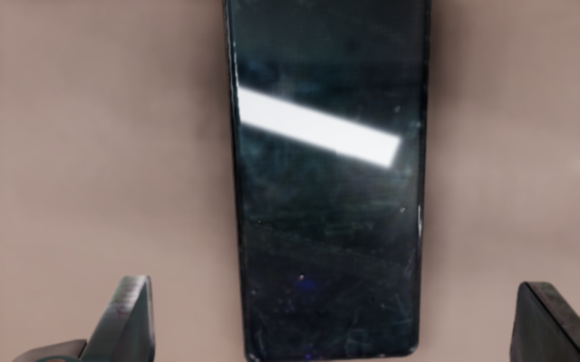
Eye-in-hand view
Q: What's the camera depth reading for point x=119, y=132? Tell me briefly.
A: Somewhere near 9.9 inches.
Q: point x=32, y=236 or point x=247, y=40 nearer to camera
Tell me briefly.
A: Point x=247, y=40 is nearer.
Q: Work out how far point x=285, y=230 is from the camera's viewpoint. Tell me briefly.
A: Looks like 9.8 inches.
